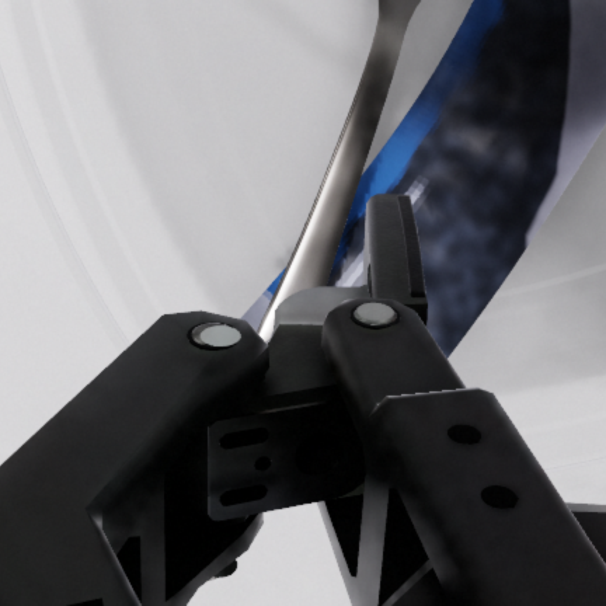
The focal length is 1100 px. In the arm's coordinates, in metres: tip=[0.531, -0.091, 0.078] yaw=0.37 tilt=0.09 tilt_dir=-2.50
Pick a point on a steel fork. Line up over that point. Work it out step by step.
Steel fork: at (327, 220)
Going straight down, the gripper lands at: (495, 103)
Error right in the image ≈ -0.033 m
Error up in the image ≈ -0.017 m
Image right, in the arm's axes = (cos(yaw), sin(yaw)) = (cos(0.37), sin(0.37)) = (0.932, 0.362)
Image up, in the arm's axes = (-sin(yaw), cos(yaw)) = (-0.362, 0.932)
Move = error right * image right + error up * image up = -0.033 * (0.932, 0.362) + (-0.017) * (-0.362, 0.932) = (-0.025, -0.028) m
Target = tip + move = (0.531, -0.091) + (-0.025, -0.028) = (0.506, -0.119) m
Length of the move = sqrt((-0.025)^2 + (-0.028)^2) = 0.038 m
Lined up to begin with (within 0.02 m)? 0.038 >= 0.02, so no
